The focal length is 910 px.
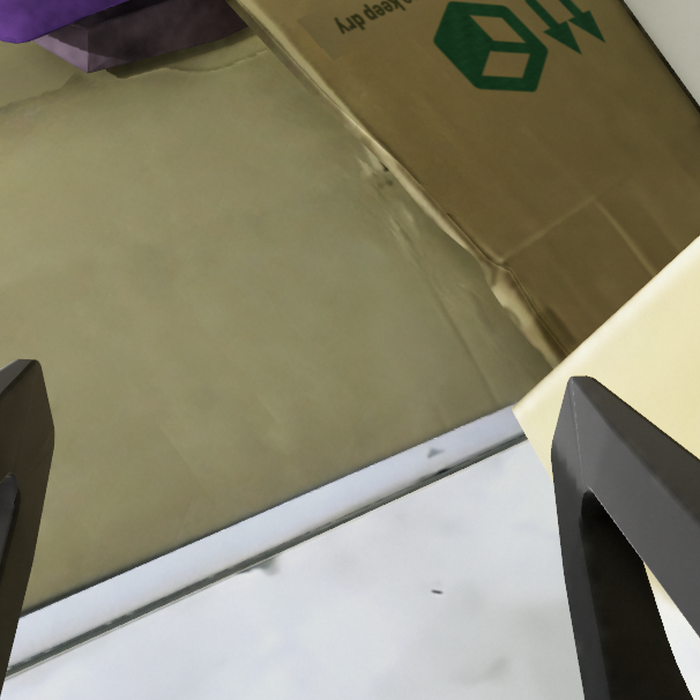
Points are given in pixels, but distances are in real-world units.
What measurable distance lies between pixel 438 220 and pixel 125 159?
347mm

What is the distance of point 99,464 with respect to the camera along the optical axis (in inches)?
33.18

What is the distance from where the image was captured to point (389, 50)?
988 mm

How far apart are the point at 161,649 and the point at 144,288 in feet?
1.196

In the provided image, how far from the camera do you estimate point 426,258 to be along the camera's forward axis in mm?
1023

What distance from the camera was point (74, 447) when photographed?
844 mm

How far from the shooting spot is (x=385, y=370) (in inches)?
37.50

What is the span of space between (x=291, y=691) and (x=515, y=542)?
0.797 ft

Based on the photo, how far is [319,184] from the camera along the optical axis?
3.379ft

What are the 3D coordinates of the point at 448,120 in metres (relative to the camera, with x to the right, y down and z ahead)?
(0.104, -0.244, 0.968)

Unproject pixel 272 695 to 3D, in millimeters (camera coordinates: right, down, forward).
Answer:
(-63, 277, 737)

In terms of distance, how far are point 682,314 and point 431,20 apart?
34.36 inches

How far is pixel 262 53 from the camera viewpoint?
1.089m

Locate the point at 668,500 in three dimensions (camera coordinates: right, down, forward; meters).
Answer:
(0.029, 0.014, 0.085)

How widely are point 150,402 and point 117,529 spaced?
4.95 inches

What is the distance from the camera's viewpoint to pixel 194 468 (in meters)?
0.863

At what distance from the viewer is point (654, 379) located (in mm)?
252

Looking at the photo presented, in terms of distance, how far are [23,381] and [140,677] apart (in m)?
0.674
